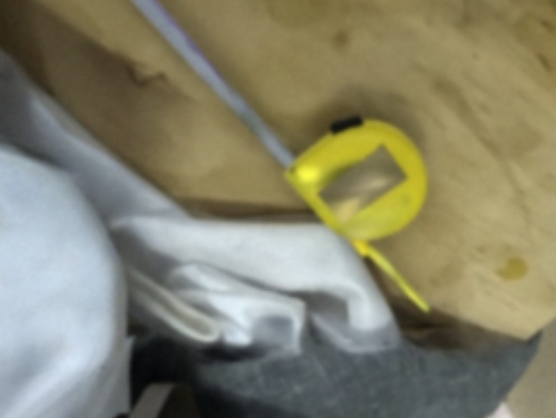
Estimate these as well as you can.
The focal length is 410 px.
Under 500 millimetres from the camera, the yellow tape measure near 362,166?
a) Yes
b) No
a)
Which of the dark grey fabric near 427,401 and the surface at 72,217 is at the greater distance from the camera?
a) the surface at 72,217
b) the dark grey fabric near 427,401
b)
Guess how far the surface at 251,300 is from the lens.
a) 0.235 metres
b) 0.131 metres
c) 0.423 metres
a)
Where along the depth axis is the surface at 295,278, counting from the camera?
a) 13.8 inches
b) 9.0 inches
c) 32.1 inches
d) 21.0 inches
b)
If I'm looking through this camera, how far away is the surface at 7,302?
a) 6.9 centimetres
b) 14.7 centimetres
b)
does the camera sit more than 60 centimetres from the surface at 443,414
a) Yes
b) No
b)
